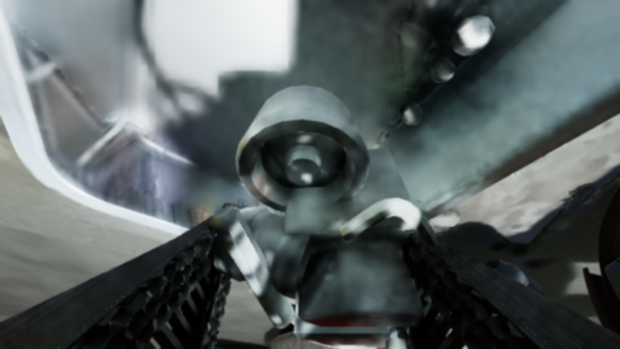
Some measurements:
I'd like the distance from the camera to the surface at x=95, y=167. Measure in centimeters. Round it.
12 cm or so.

What's the camera depth reading for the grey mechanical component at pixel x=361, y=267 in centimeters? Round it.
It's about 7 cm away.

Distance from the surface at x=38, y=282 to the grey mechanical component at pixel x=361, y=267 in centimeters? Round it.
Around 200 cm.

What's the depth of the surface at x=38, y=282 in this frame in centimeters? Round it.
Roughly 120 cm from the viewpoint.

How far away from the viewer does the surface at x=602, y=245 sit in centimeters? Round it.
Estimated at 57 cm.

At what distance from the camera does the surface at x=29, y=80 appear in centimeters? Round it.
Depth: 8 cm.

